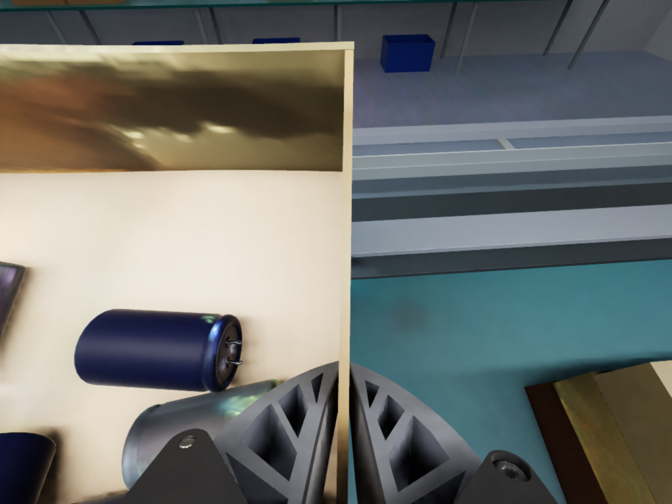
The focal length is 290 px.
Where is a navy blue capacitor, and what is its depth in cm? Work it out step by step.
Location: (138, 347)
Edge pixels: (156, 389), (161, 311)
Size in pixels = √((161 − 156)² + (389 − 311)²) = 78 px
Physical size ≈ 3.4 cm
Distance from the camera = focal length × physical size / size in pixels = 290 × 3.4 / 78 = 12.6 cm
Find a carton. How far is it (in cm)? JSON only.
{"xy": [615, 449], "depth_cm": 34.7}
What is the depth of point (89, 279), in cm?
16.5
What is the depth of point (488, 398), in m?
0.497
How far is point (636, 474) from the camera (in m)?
0.323
